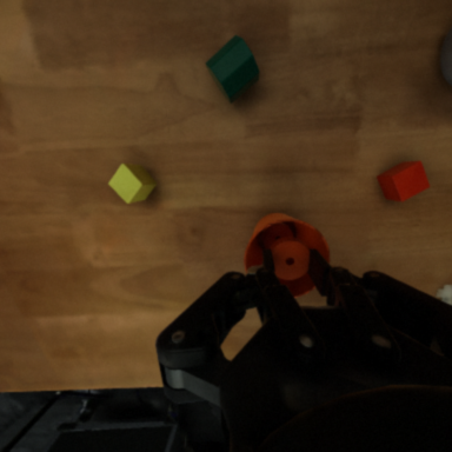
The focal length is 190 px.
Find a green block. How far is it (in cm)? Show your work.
Location: (241, 72)
Edges: (216, 84), (251, 53)
Span in the image = sqrt((251 - 216)**2 + (84 - 53)**2) = 47 px
True span ~ 4.2 cm
Depth = focal length * true span / span in the image = 190 * 4.2 / 47 = 17.0 cm
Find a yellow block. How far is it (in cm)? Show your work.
Location: (126, 186)
Edges: (119, 195), (145, 169)
Span in the image = sqrt((145 - 119)**2 + (195 - 169)**2) = 37 px
True span ~ 4.3 cm
Depth = focal length * true span / span in the image = 190 * 4.3 / 37 = 22.1 cm
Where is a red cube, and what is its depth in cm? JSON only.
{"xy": [411, 172], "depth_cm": 20.5}
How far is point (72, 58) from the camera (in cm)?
20.4
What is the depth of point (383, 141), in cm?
22.5
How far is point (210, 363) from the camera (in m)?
0.072
